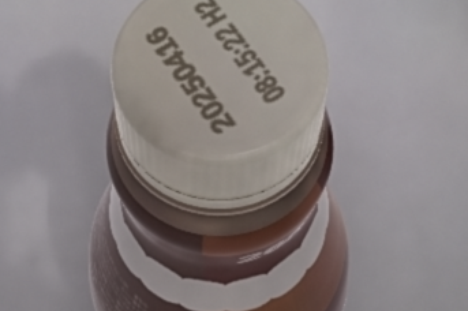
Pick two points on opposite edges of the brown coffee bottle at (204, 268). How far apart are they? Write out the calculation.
Actual size: about 5.4 cm
Edge pixels: (88, 268), (349, 270)
Apparent size = sqrt((349 - 88)^2 + (270 - 268)^2) = 261 px
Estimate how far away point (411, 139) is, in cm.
31.8
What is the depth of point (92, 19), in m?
0.341
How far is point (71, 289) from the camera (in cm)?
30.3
